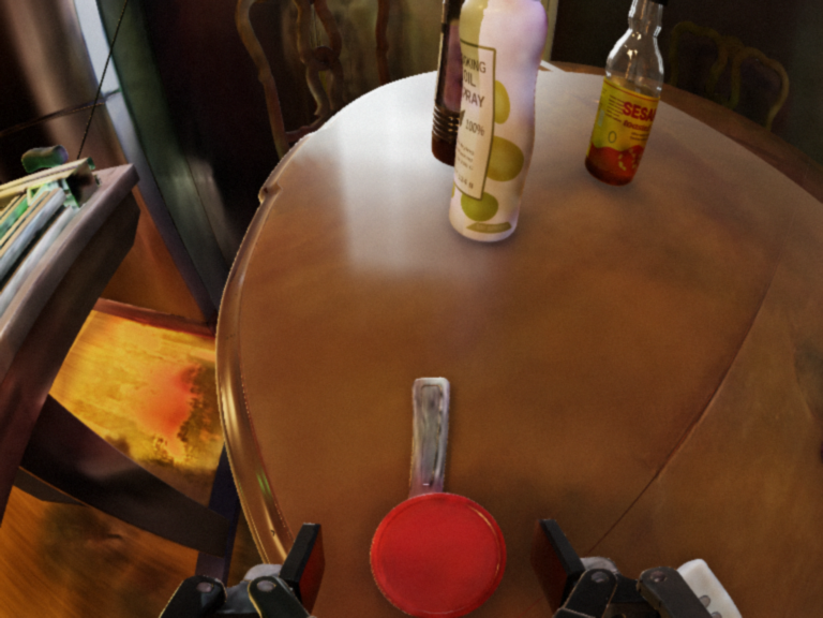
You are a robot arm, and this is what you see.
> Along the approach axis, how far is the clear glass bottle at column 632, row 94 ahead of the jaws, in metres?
The clear glass bottle at column 632, row 94: 0.138 metres.
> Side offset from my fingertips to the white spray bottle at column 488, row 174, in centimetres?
Approximately 4.2 centimetres right.
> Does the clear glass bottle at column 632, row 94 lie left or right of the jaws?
Going by the photo, right.
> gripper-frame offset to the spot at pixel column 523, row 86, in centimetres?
You'd move 5.7 centimetres right, 21.7 centimetres up and 5.9 centimetres forward.
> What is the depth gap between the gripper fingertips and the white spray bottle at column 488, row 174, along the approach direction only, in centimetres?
Estimated 10.1 centimetres.
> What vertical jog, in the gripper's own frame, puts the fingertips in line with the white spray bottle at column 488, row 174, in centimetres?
It's 17.4 centimetres up in the gripper's frame.
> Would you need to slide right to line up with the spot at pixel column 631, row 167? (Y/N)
Y
